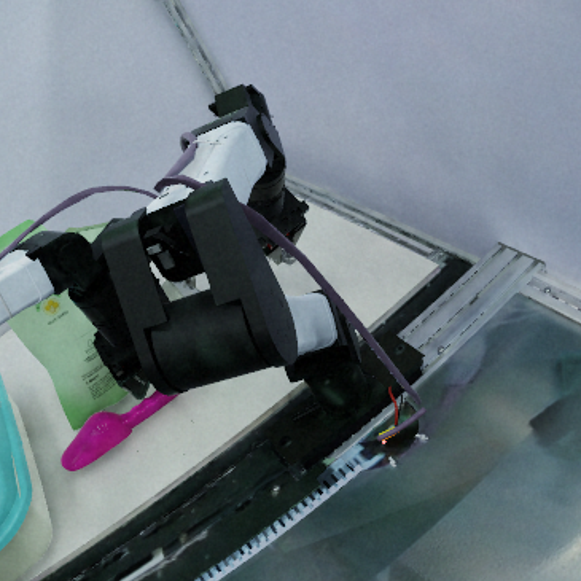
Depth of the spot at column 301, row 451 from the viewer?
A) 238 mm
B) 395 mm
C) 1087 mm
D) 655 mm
D)
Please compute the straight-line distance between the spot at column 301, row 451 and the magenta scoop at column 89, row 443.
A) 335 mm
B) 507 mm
A)
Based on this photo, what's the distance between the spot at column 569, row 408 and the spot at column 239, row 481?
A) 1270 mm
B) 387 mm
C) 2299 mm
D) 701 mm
B)
